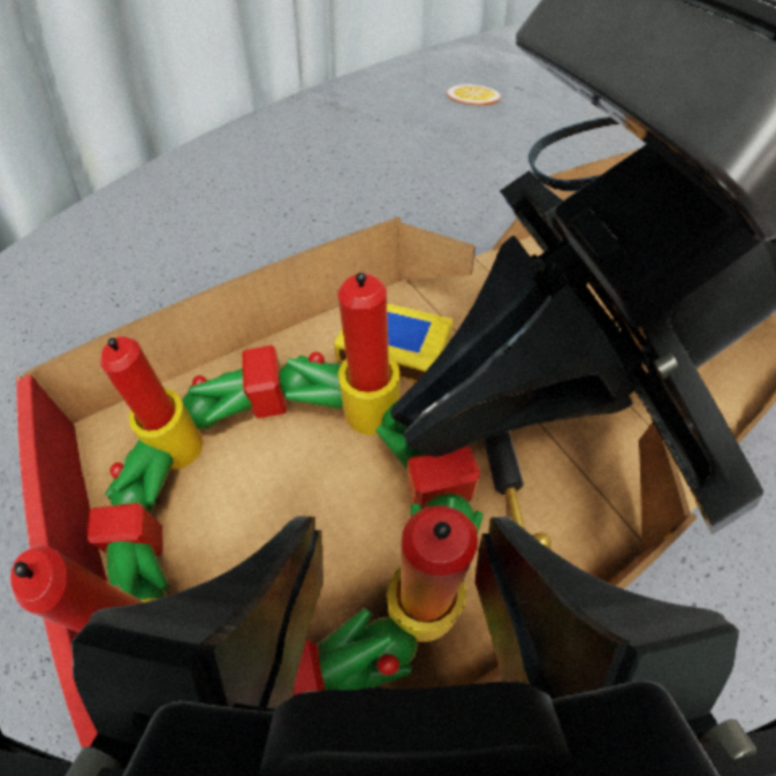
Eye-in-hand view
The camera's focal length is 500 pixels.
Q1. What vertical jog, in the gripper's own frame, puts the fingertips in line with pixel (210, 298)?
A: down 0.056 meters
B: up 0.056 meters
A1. B: up 0.056 meters

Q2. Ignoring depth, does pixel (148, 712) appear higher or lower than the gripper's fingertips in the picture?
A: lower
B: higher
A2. A: lower

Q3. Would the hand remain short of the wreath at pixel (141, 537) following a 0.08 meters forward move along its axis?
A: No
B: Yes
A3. A: No

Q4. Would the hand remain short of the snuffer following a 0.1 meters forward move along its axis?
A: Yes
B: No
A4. B: No

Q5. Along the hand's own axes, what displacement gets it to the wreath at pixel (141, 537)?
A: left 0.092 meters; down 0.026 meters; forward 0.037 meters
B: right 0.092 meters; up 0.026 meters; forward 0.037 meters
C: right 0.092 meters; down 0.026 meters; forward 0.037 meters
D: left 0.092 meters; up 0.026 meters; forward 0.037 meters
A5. A: left 0.092 meters; down 0.026 meters; forward 0.037 meters

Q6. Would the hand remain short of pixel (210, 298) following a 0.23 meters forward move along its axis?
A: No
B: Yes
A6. A: No

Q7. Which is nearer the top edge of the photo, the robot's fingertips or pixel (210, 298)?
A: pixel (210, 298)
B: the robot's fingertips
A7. A: pixel (210, 298)

